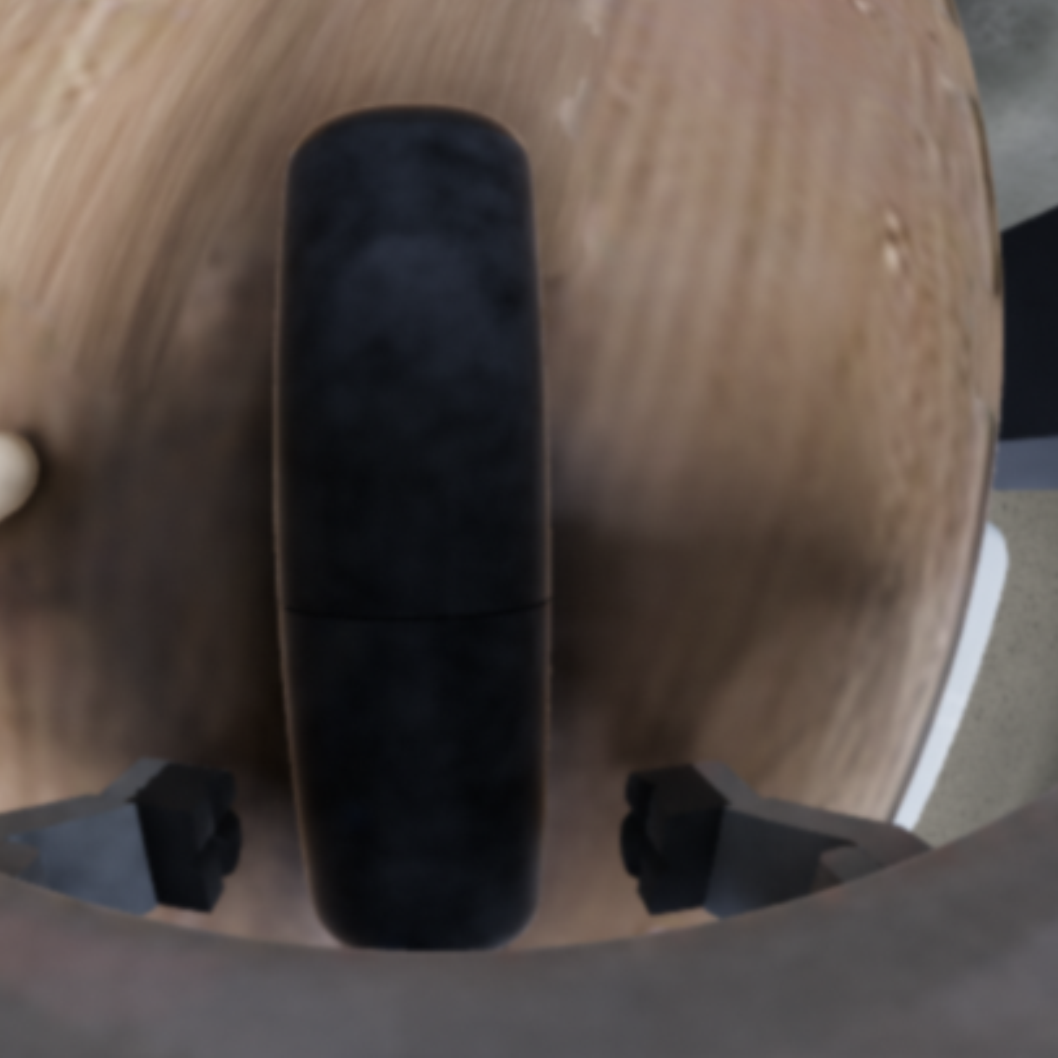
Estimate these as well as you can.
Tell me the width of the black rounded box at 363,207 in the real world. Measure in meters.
About 0.038 meters.
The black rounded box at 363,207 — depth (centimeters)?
7.5 centimeters or so.
